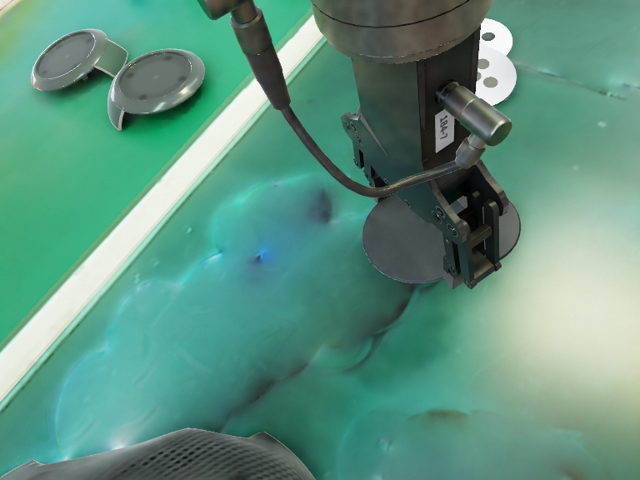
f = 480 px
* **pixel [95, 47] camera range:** 464 mm
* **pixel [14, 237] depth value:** 390 mm
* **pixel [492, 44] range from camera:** 391 mm
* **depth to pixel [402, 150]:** 194 mm
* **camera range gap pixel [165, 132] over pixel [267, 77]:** 279 mm
